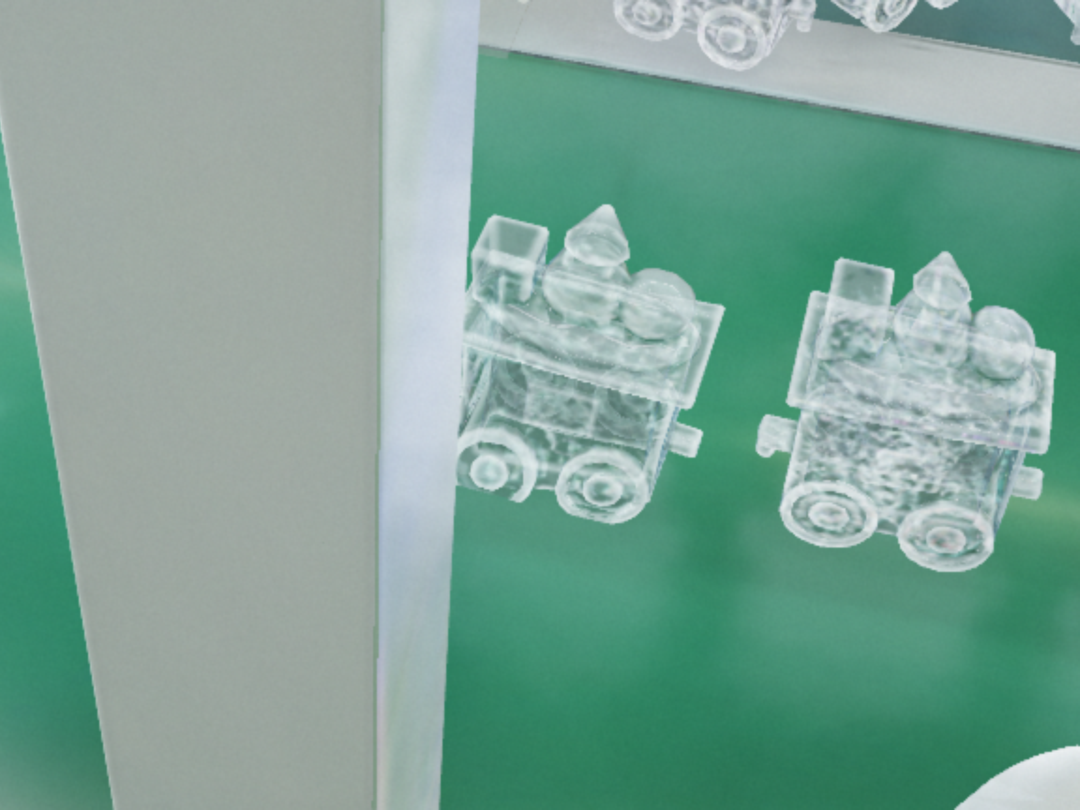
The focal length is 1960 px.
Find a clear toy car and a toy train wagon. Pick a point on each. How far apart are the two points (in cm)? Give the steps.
Clear toy car: at (938, 394), depth ≈ 42.5 cm
Toy train wagon: at (537, 407), depth ≈ 45.4 cm
Gap across the image ≈ 8.4 cm
Depth gap = 45.4 - 42.5 = 2.9 cm
Distance = √(gap across the image² + depth gap²) = √(8.4² + 2.9²) = 8.9 cm
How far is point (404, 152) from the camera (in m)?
0.195
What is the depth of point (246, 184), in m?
0.194
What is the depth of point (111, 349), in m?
0.217
